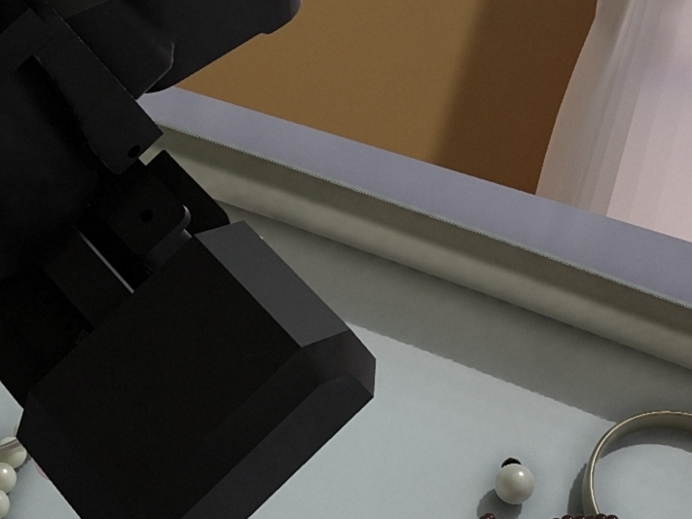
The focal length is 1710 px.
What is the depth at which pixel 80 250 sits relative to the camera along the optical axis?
341 millimetres

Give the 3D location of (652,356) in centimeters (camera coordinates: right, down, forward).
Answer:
(10.7, 3.4, 60.0)

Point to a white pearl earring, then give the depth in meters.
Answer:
(515, 489), 0.549 meters

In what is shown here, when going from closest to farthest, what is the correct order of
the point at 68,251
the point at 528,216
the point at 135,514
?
the point at 135,514 → the point at 68,251 → the point at 528,216

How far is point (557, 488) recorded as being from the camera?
22.18 inches

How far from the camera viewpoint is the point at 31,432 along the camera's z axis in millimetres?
328

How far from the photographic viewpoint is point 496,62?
1.78 metres

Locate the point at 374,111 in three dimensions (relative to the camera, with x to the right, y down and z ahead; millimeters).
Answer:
(29, -149, 1721)

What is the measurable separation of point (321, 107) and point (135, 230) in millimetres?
1380

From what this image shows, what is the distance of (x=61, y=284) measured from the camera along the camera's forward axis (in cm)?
33.9

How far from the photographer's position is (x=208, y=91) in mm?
1722

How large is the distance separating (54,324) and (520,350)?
0.28 metres

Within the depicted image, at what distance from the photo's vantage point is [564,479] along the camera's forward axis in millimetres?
566

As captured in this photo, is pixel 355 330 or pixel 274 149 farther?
pixel 274 149

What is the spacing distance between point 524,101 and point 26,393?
1.42m

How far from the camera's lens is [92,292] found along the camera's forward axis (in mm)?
336

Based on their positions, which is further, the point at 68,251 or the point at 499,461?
the point at 499,461
